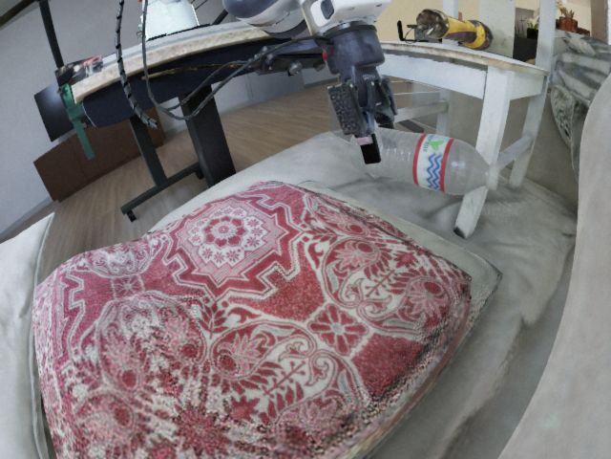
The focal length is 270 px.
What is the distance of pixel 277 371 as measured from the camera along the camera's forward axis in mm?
174

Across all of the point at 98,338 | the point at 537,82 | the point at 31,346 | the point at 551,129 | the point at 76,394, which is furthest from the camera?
the point at 551,129

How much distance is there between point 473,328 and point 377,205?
28.6 centimetres

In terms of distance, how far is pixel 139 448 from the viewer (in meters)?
0.106

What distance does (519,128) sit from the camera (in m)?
0.508

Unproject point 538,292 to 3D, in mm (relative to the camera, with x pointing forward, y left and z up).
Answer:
(284, -346, -93)

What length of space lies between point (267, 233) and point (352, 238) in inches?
3.44

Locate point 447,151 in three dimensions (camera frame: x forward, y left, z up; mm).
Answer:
(255, -154, 85)

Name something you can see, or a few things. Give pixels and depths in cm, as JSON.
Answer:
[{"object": "red patterned pillow", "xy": [234, 359], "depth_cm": 18.1}, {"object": "clear plastic water bottle", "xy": [454, 177], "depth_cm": 25.5}, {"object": "white wooden chair", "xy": [457, 71], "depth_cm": 27.8}]

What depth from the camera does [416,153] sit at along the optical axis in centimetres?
27.9

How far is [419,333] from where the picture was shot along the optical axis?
0.182 meters

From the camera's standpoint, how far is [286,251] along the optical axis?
0.843 ft

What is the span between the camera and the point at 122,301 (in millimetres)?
204

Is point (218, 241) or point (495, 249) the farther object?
point (495, 249)

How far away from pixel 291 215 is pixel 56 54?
851 mm

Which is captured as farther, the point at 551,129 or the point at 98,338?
the point at 551,129

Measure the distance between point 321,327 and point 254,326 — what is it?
54 millimetres

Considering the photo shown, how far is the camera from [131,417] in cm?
12.4
